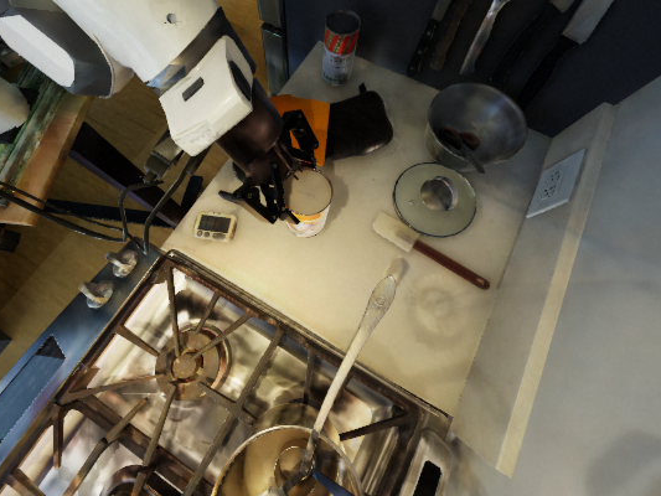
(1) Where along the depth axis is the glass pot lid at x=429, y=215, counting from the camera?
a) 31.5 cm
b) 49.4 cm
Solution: b)
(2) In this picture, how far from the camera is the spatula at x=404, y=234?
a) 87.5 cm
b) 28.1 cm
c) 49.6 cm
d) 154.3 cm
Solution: c)
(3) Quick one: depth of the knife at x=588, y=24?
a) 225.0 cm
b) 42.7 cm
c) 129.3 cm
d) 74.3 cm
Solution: b)
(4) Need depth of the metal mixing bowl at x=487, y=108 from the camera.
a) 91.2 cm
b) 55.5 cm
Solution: b)
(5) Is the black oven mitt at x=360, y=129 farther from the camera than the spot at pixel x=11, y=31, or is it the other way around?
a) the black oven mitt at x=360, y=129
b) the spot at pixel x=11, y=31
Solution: a)
